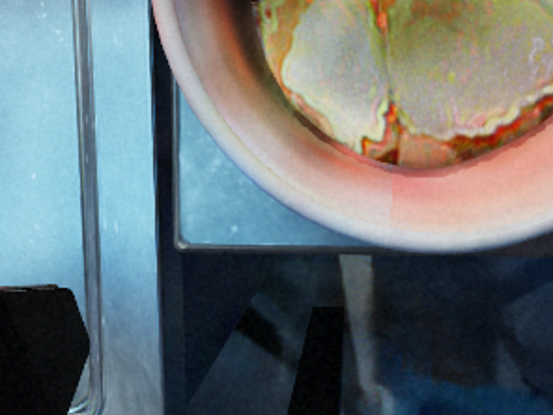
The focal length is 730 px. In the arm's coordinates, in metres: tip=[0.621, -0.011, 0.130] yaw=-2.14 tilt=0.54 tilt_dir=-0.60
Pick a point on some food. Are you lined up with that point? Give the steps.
Food: pixel (337, 34)
Spot straight below the gripper: (372, 194)
Gap right in the picture ≈ -0.011 m
Gap up in the picture ≈ 0.051 m
Picture right, in the arm's axes = (cos(yaw), sin(yaw)) = (cos(-2.14), sin(-2.14)) = (-0.539, -0.842)
Picture up, in the arm's axes = (-sin(yaw), cos(yaw)) = (0.842, -0.539)
Move = gap right × picture right + gap up × picture up = -0.011 × (-0.539, -0.842) + 0.051 × (0.842, -0.539) = (0.049, -0.018) m
Goal = tip + move = (0.621, -0.011) + (0.049, -0.018) = (0.670, -0.029) m
Length of the move = √(0.049² + (-0.018)²) = 0.052 m
Lined up (within 0.02 m)? 0.052 ≥ 0.02, so no
